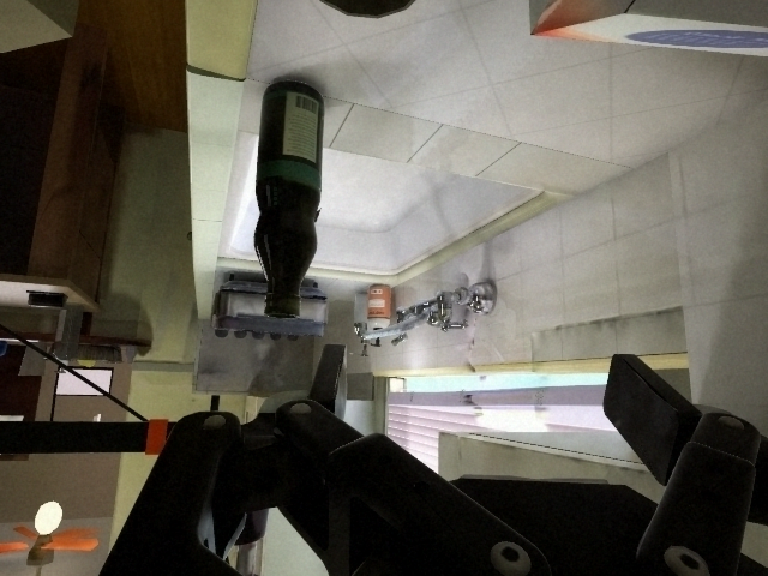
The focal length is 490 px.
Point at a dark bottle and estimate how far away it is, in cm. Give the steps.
Position in the image: (292, 142)
Endpoints: (283, 318), (292, 80)
Size in pixels = √((292 − 283)² + (318 − 80)²) = 238 px
Real size ≈ 23.8 cm
Depth = focal length × real size ÷ size in pixels = 490 × 23.8 ÷ 238 = 49.0 cm
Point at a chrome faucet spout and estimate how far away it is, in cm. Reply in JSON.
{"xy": [408, 324], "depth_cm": 102.3}
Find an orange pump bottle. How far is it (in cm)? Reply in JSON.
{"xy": [382, 311], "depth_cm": 143.3}
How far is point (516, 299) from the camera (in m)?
0.895
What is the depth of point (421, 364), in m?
1.249
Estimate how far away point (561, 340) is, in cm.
77.4
